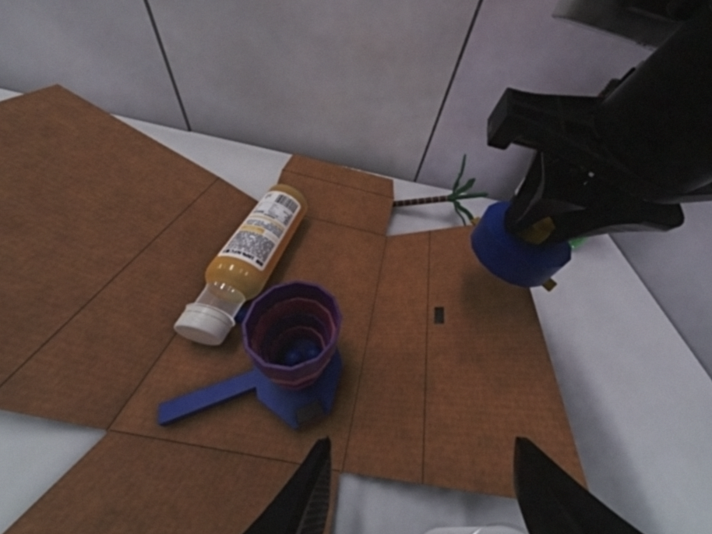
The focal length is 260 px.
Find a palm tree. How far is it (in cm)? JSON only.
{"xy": [434, 200], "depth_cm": 40.9}
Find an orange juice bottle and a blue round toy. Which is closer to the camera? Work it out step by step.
Orange juice bottle: at (233, 263), depth ~ 24.3 cm
Blue round toy: at (491, 242), depth ~ 19.6 cm
Depths: 19.6 < 24.3
Closer: blue round toy
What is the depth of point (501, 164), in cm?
46.2
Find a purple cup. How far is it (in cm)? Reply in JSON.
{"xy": [290, 308], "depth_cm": 21.3}
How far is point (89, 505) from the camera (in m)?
0.155
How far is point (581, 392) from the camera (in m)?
0.291
